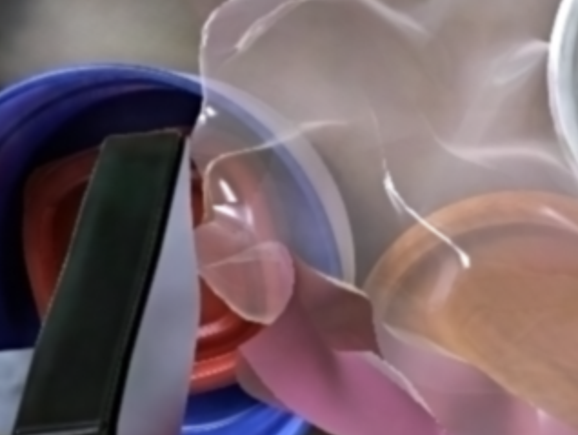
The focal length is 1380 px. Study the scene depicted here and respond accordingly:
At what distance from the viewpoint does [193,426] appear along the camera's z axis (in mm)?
371

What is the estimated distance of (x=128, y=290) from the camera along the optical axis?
10.3 cm

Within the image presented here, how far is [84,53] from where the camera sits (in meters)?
0.366

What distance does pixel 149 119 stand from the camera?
361 millimetres

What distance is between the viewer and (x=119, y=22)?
363 mm

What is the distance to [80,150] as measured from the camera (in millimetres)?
366

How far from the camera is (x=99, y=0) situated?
363 millimetres
